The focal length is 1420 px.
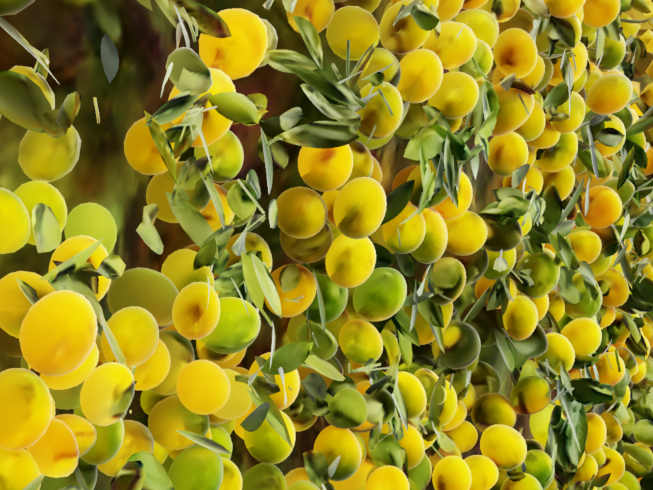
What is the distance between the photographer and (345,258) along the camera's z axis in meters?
1.461

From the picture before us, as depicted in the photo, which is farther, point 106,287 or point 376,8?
point 376,8

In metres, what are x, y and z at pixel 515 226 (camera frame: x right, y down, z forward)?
(0.226, -0.022, 1.703)

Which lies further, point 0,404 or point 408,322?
point 408,322

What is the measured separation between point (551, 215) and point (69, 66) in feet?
2.319

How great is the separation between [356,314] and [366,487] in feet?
0.645

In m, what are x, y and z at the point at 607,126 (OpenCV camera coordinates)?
(0.414, -0.175, 2.097)

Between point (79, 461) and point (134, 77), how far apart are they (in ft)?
1.279

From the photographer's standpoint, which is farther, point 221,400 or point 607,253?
point 607,253

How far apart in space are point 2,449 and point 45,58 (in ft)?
1.006

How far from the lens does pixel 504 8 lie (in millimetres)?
1683

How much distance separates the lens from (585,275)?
6.400 ft

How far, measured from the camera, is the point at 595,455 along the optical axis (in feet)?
7.052

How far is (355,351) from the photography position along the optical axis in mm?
1577

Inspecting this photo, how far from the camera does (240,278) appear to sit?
136.4 centimetres

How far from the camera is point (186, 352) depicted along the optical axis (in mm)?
1341

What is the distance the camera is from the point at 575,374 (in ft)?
7.017
